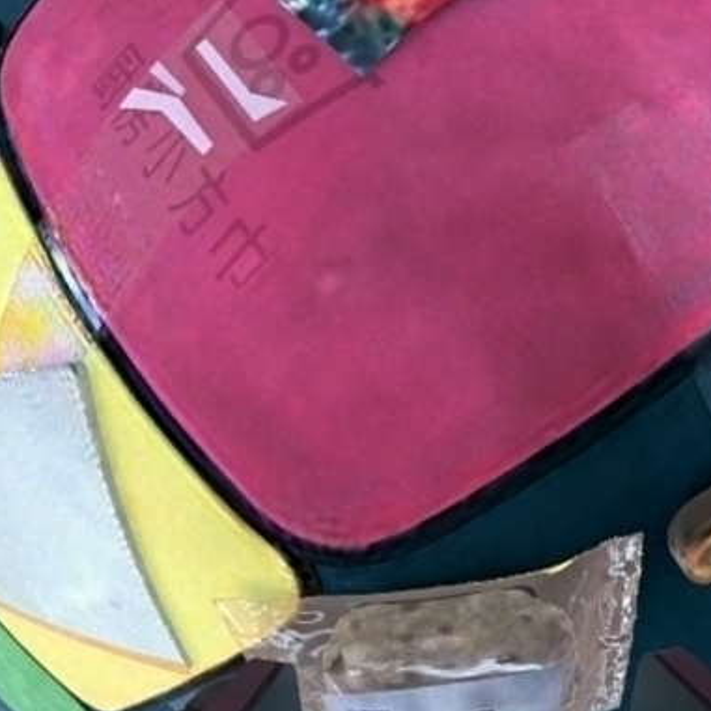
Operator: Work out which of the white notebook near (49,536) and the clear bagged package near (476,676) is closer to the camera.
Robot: the clear bagged package
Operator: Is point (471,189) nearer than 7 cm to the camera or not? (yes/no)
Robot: no
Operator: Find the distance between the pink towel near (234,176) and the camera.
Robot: around 11.4 cm
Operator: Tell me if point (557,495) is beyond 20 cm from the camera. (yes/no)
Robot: no
